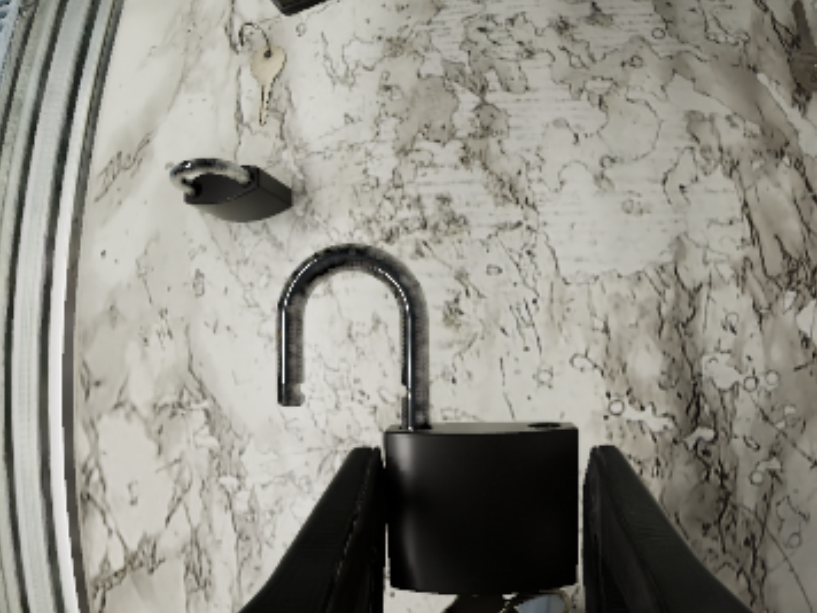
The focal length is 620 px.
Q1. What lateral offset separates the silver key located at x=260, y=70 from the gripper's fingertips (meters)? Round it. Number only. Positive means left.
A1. 0.09

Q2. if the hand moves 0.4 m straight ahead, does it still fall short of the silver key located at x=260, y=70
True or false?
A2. False

